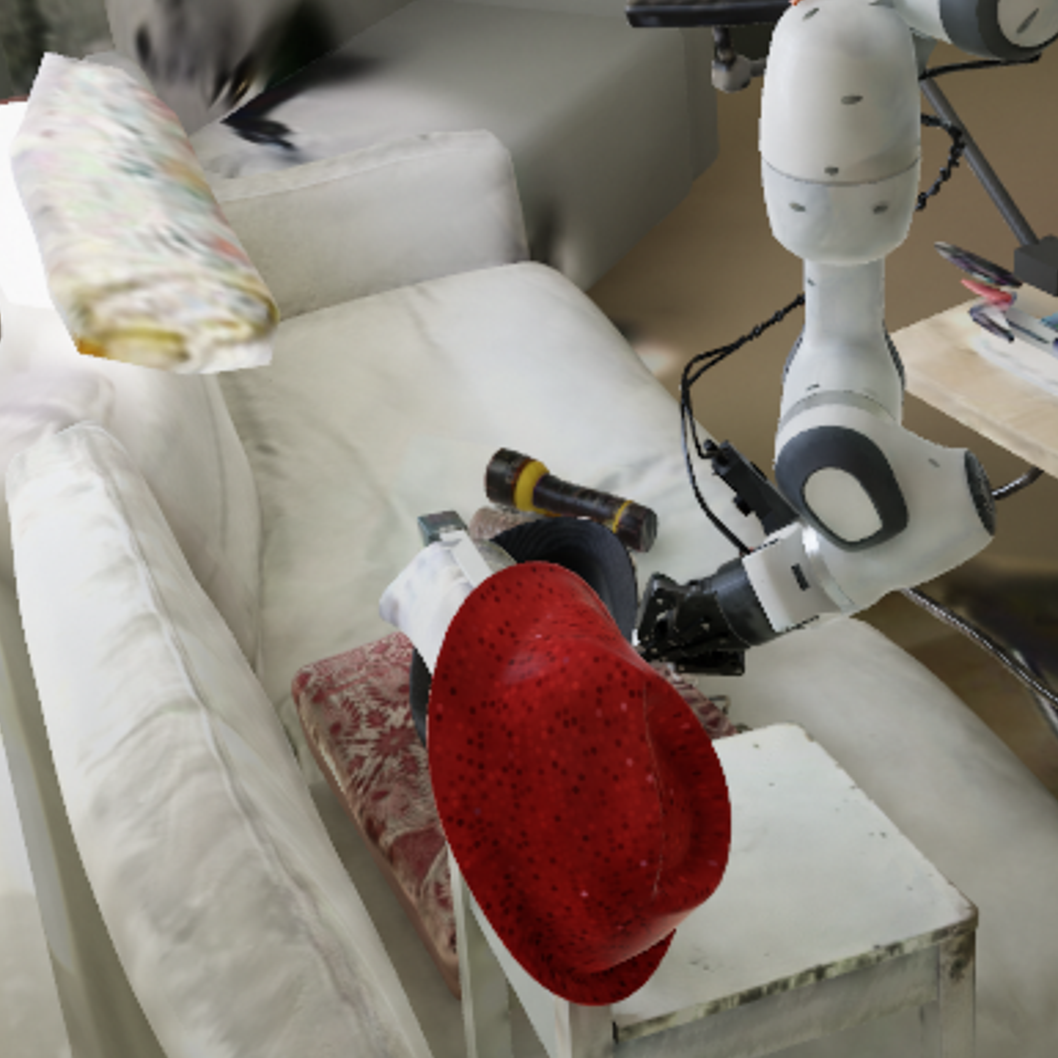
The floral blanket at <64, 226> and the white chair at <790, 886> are three feet apart.
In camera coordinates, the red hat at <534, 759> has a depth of three feet.
